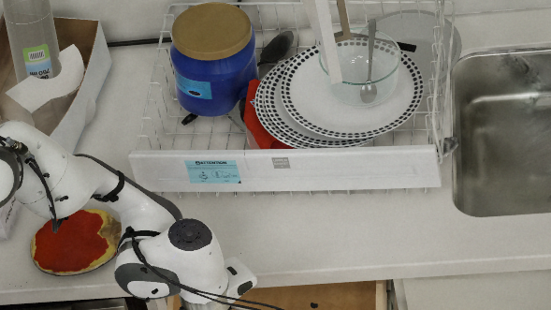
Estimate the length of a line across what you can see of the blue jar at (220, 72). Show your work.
Real size ≈ 16.1 cm
Endpoints: (174, 84), (257, 64)
Size in the image = √((257 − 174)² + (84 − 64)²) = 85 px
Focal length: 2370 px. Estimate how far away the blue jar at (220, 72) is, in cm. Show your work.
Depth = focal length × real size ÷ size in the image = 2370 × 16.1 ÷ 85 = 448.9 cm
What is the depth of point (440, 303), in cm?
428.4
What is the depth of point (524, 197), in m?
4.418
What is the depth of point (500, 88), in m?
4.586
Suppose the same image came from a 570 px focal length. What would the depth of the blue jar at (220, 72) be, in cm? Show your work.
Depth = focal length × real size ÷ size in the image = 570 × 16.1 ÷ 85 = 108.0 cm
